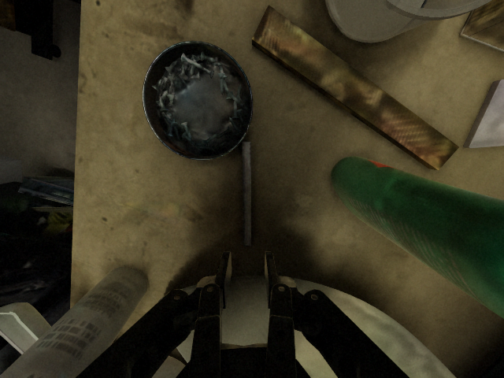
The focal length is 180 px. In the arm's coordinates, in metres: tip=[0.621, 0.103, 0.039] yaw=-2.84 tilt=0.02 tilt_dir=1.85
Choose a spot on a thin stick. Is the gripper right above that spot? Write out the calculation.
Thin stick: at (248, 243)
Where the gripper would land: (248, 232)
Offset right in the image ≈ 0.000 m
Offset up in the image ≈ -0.014 m
Image right, in the arm's axes = (cos(yaw), sin(yaw)) = (cos(-2.84), sin(-2.84)) = (-0.955, -0.297)
Image up, in the arm's axes = (-sin(yaw), cos(yaw)) = (0.297, -0.955)
Move = offset right × image right + offset up × image up = 0.000 × (-0.955, -0.297) + (-0.014) × (0.297, -0.955) = (-0.004, 0.013) m
New position = tip + move = (0.621, 0.103) + (-0.004, 0.013) = (0.617, 0.116) m
Distance to move = √((-0.004)² + 0.013²) = 0.014 m
Lined up (within 0.02 m)? 0.014 < 0.02, so yes
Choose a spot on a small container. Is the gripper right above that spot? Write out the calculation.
Small container: at (197, 111)
Where the gripper would land: (248, 232)
Offset right in the image ≈ -0.044 m
Offset up in the image ≈ 0.125 m
Image right, in the arm's axes = (cos(yaw), sin(yaw)) = (cos(-2.84), sin(-2.84)) = (-0.955, -0.297)
Image up, in the arm's axes = (-sin(yaw), cos(yaw)) = (0.297, -0.955)
Move = offset right × image right + offset up × image up = -0.044 × (-0.955, -0.297) + 0.125 × (0.297, -0.955) = (0.079, -0.106) m
New position = tip + move = (0.621, 0.103) + (0.079, -0.106) = (0.700, -0.003) m
Distance to move = √(0.079² + (-0.106)²) = 0.132 m
Lined up (within 0.02 m)? 0.132 ≥ 0.02, so no
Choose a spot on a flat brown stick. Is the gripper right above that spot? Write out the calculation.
Flat brown stick: at (380, 116)
Where the gripper would land: (248, 232)
Offset right in the image ≈ 0.120 m
Offset up in the image ≈ 0.121 m
Image right, in the arm's axes = (cos(yaw), sin(yaw)) = (cos(-2.84), sin(-2.84)) = (-0.955, -0.297)
Image up, in the arm's axes = (-sin(yaw), cos(yaw)) = (0.297, -0.955)
Move = offset right × image right + offset up × image up = 0.120 × (-0.955, -0.297) + 0.121 × (0.297, -0.955) = (-0.079, -0.151) m
New position = tip + move = (0.621, 0.103) + (-0.079, -0.151) = (0.542, -0.048) m
Distance to move = √((-0.079)² + (-0.151)²) = 0.170 m
Lined up (within 0.02 m)? 0.170 ≥ 0.02, so no
